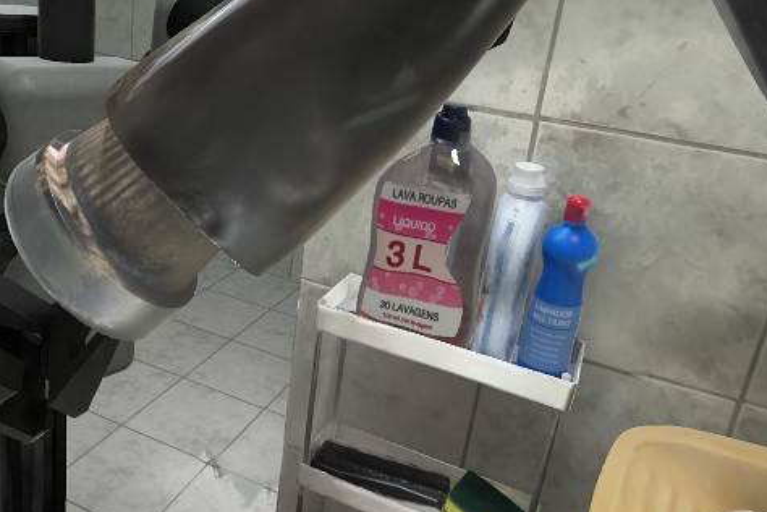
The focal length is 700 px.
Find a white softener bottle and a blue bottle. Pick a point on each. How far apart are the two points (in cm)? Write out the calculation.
White softener bottle: at (494, 302), depth ≈ 86.1 cm
Blue bottle: at (550, 316), depth ≈ 83.6 cm
Gap in the image plane ≈ 6.3 cm
Depth gap = 86.1 - 83.6 = 2.5 cm
Distance = √(gap in the image plane² + depth gap²) = √(6.3² + 2.5²) = 6.8 cm
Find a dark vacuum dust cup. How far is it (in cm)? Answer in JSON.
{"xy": [275, 130], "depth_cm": 24.5}
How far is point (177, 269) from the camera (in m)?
0.297
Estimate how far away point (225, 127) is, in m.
0.244
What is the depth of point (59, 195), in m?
0.279
